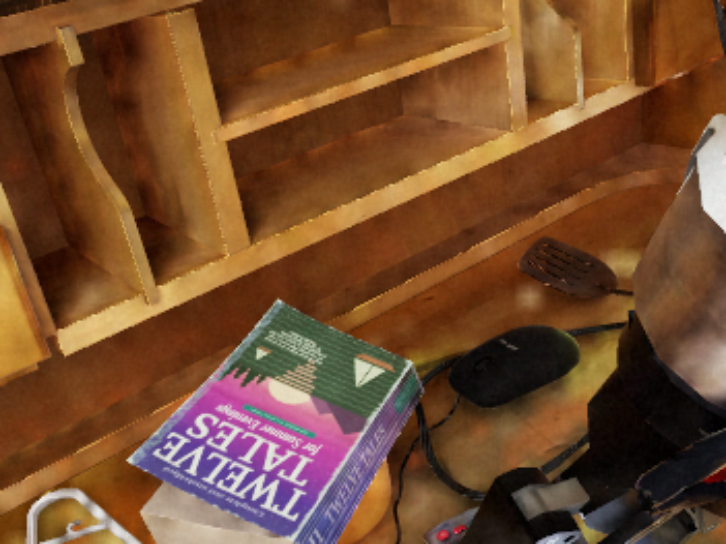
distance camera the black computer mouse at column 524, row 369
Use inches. roughly 24.4 in
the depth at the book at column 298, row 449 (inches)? roughly 18.5 in
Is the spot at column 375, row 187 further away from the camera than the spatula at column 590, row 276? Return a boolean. false
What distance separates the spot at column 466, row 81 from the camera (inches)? roughly 27.7 in
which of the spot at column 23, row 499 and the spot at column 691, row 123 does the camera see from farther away the spot at column 691, row 123
